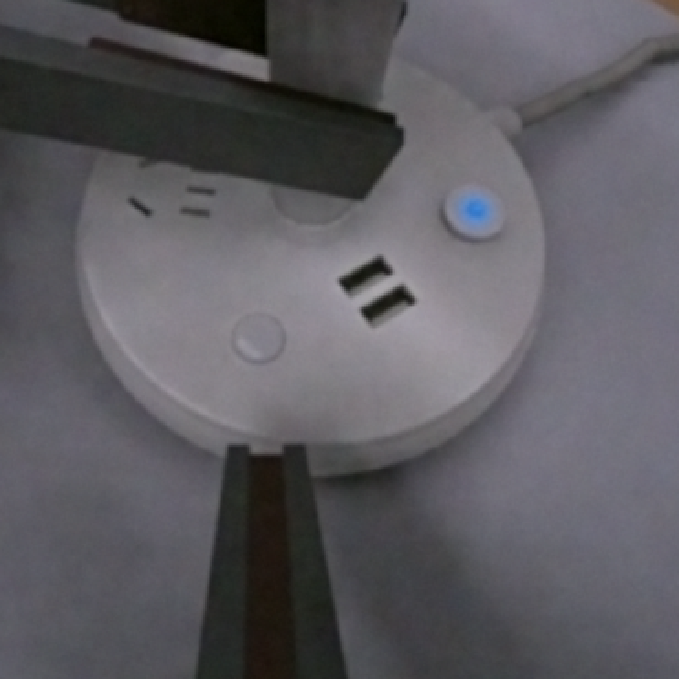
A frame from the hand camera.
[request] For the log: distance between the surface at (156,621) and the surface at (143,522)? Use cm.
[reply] Estimated: 2.0cm.
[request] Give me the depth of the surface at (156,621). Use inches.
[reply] Maybe 6.1in.
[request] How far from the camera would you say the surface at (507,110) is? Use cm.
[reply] The depth is 18.7cm.
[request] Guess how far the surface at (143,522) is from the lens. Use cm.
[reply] That's 16.2cm.
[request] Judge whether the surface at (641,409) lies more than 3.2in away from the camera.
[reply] yes
